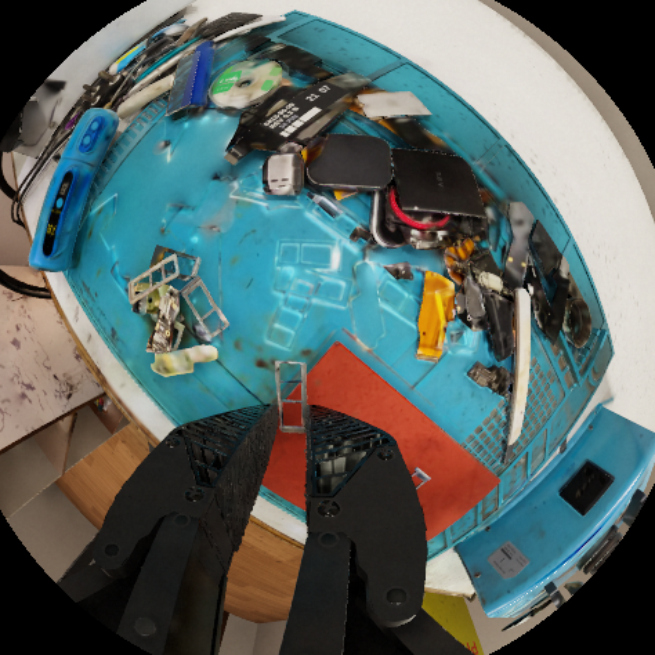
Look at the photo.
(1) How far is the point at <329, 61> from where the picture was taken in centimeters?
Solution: about 10.5 centimetres
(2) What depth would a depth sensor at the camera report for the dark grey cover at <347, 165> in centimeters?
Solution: about 11.2 centimetres
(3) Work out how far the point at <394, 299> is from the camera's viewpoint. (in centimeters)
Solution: about 12.9 centimetres
